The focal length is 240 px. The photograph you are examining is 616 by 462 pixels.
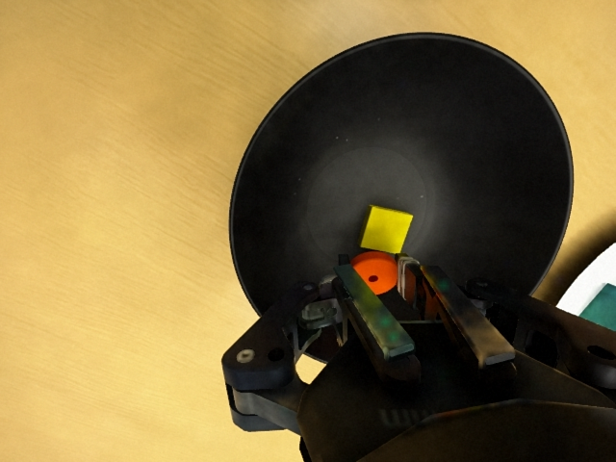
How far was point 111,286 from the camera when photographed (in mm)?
191

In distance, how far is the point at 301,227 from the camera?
18.0cm

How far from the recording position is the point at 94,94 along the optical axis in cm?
15.2

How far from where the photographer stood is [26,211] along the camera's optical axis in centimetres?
17.1

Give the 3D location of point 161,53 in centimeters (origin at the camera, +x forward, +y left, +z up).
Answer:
(14.7, 9.0, 10.9)

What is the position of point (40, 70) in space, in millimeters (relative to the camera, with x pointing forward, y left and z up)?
(147, 164, 98)

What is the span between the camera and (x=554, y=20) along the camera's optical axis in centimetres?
15.2

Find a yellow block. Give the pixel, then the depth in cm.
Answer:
(391, 235), 17.6 cm

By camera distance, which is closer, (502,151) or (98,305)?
(502,151)

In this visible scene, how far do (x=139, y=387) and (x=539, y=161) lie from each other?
34.6 cm

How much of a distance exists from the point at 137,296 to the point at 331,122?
0.661ft

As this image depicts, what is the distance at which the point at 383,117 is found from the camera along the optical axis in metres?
0.154

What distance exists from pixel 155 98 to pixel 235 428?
303mm

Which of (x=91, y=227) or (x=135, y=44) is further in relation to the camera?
(x=91, y=227)

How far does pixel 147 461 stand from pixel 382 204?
0.354 m

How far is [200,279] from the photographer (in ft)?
0.634

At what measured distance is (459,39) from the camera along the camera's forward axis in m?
0.095

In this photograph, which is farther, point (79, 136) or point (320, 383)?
point (79, 136)
